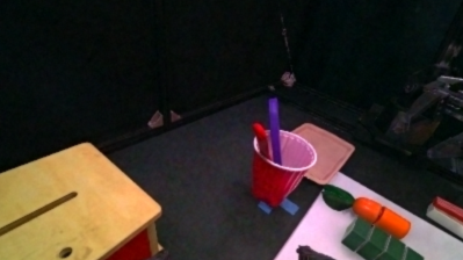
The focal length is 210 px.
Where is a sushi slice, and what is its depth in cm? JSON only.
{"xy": [374, 237], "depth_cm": 29.9}
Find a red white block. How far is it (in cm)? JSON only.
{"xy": [450, 222], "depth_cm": 38.3}
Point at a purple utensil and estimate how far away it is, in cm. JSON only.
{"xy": [274, 120], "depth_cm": 33.1}
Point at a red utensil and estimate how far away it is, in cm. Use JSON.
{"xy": [260, 132], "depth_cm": 23.3}
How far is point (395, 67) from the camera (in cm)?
67.8
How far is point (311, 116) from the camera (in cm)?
68.2
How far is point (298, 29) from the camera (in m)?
0.771
